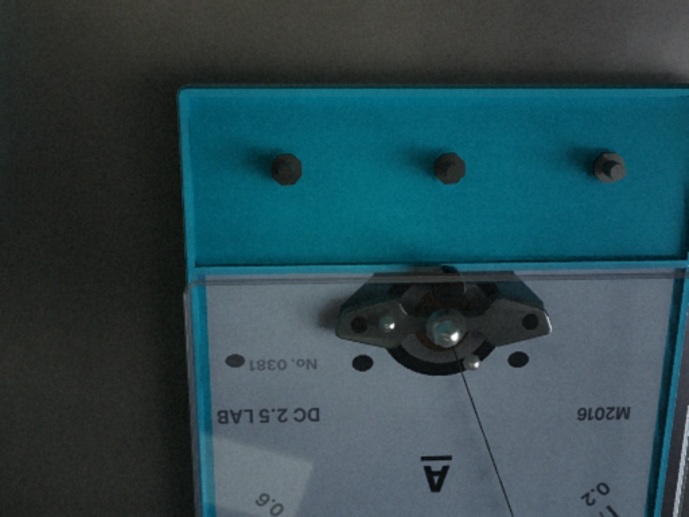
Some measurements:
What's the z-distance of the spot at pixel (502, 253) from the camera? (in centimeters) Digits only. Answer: 15.3
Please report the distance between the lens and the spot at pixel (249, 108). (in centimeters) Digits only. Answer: 14.2
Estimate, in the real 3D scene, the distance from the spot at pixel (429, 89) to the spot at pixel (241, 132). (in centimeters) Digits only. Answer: 3.3
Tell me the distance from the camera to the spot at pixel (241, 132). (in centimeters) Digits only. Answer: 14.3
